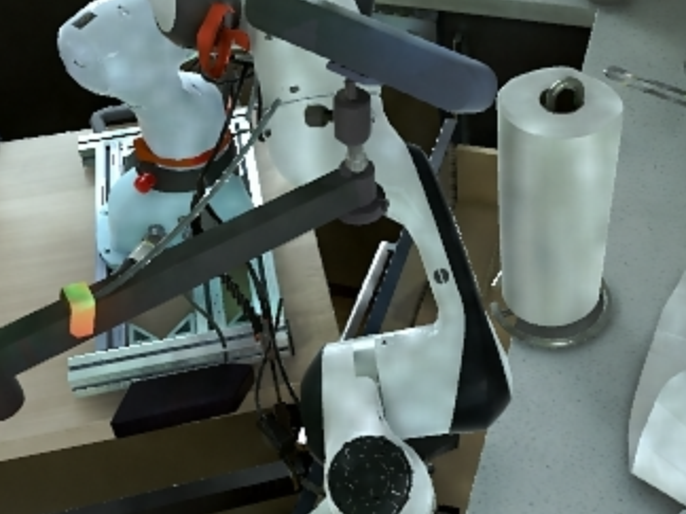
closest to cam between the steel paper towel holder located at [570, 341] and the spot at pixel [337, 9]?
The spot at pixel [337, 9].

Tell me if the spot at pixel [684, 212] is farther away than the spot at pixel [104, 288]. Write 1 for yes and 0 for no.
1

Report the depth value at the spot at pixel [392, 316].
1.286 meters.

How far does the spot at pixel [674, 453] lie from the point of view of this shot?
0.953 meters.

